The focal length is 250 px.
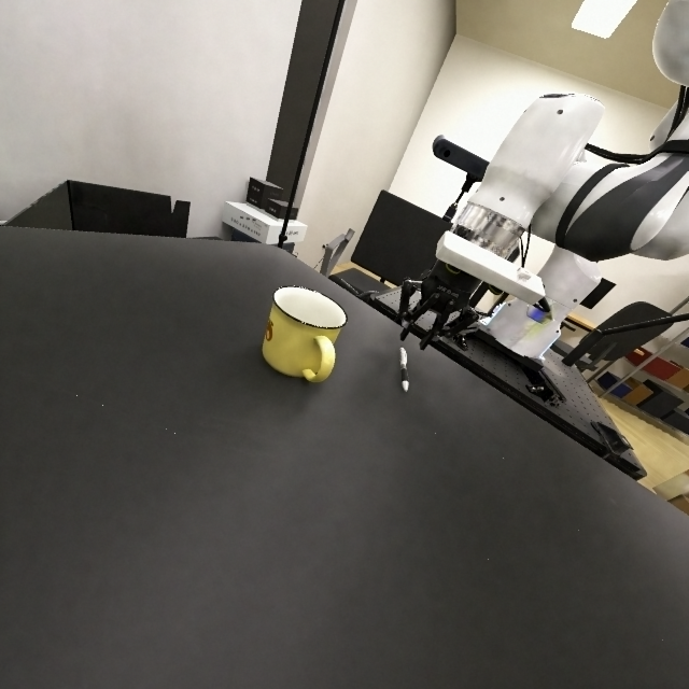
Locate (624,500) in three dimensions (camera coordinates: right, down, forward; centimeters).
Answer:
(43.5, 24.1, 39.6)

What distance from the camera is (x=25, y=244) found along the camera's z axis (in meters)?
0.33

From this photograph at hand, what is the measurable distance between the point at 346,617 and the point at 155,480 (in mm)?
161

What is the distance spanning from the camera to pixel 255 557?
17.3 cm

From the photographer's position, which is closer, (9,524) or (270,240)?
(9,524)

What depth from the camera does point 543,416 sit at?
556mm

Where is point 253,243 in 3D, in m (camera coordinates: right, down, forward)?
(-0.239, -0.265, 0.670)

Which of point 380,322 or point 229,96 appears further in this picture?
point 229,96

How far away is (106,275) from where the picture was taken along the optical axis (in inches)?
13.56

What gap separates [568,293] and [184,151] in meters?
1.56

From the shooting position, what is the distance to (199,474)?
20.0 cm

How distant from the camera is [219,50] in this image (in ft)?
3.51

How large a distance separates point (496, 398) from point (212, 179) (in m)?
1.63

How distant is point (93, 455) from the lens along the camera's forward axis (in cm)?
18.3

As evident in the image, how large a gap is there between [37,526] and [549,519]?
461 mm

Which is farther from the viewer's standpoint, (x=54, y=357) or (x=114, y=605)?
(x=54, y=357)

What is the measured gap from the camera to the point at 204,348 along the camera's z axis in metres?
0.31
